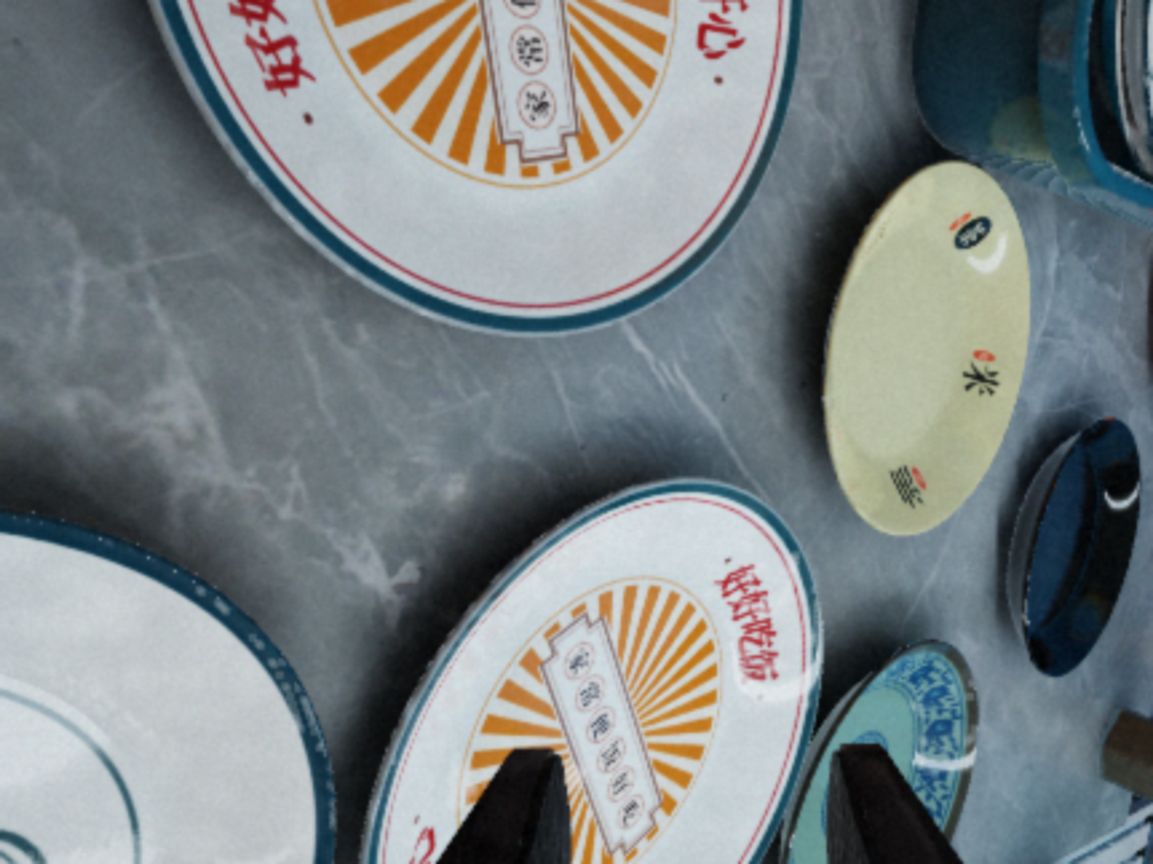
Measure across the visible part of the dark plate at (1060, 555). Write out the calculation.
Actual size: about 14.2 cm
Edge pixels: (1040, 670), (1104, 417)
Size in pixels = sqrt((1104 - 1040)^2 + (670 - 417)^2) = 261 px
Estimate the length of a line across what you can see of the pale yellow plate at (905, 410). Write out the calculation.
Actual size: about 14.6 cm
Edge pixels: (894, 534), (957, 160)
Size in pixels = sqrt((957 - 894)^2 + (534 - 160)^2) = 379 px
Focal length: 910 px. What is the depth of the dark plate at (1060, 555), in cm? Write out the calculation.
Distance = focal length * actual size / size in pixels = 910 * 14.2 / 261 = 49.5 cm
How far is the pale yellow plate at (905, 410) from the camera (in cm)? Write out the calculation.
Distance = focal length * actual size / size in pixels = 910 * 14.6 / 379 = 35.1 cm
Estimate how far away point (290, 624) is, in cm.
21.4
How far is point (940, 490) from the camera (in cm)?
38.5
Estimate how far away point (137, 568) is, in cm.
16.8
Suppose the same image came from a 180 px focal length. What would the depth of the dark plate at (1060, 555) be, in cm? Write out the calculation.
Distance = focal length * actual size / size in pixels = 180 * 14.2 / 261 = 9.8 cm
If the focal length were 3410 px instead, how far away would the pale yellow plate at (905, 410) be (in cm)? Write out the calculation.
Distance = focal length * actual size / size in pixels = 3410 * 14.6 / 379 = 131.4 cm
